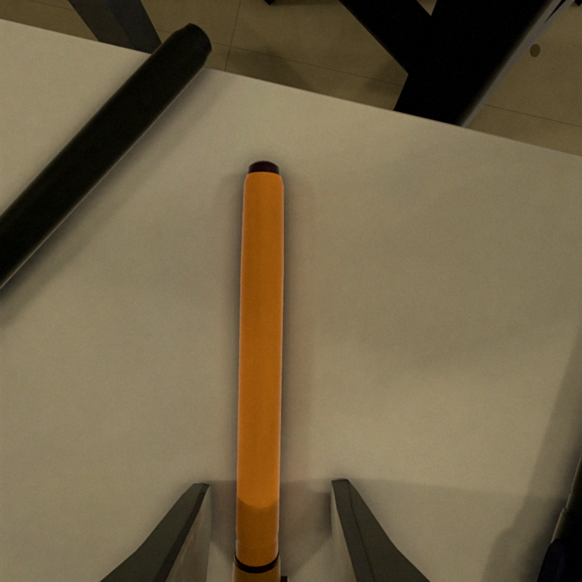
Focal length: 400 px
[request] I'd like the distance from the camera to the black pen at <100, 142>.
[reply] Around 0.093m.
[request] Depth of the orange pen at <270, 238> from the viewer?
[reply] Around 0.094m.
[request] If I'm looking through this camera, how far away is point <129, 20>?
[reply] Around 0.393m.
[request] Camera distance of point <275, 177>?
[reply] Around 0.095m.
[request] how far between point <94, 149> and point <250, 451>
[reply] Around 0.080m.
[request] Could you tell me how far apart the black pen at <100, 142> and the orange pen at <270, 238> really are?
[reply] Around 0.046m.
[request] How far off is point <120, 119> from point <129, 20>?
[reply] Around 0.395m.
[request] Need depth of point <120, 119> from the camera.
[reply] Around 0.093m.
